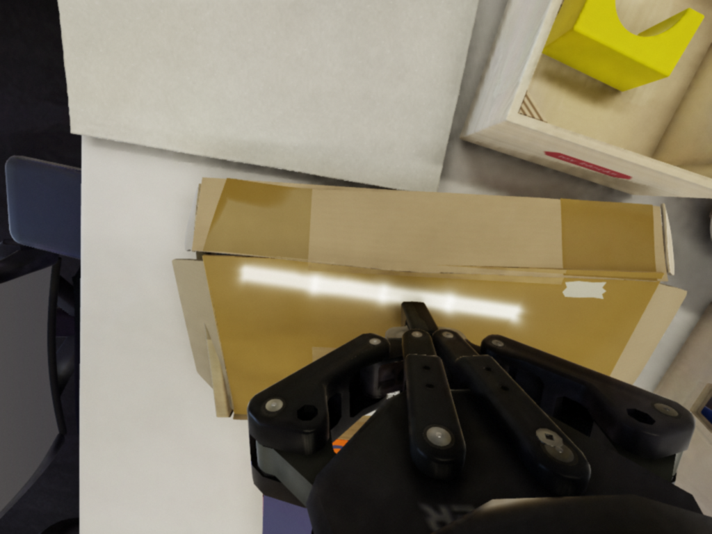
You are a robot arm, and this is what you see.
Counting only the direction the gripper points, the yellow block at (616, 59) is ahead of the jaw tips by 29mm.
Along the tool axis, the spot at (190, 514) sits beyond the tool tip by 58mm.
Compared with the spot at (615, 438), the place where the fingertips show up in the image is higher.
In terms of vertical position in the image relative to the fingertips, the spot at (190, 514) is further down.
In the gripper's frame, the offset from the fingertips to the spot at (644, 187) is 143mm to the right, 71mm up and 30mm forward.
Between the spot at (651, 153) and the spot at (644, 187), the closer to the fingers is the spot at (644, 187).
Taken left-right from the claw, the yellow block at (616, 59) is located 109mm to the right.
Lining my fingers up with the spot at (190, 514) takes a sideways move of 190mm to the left.
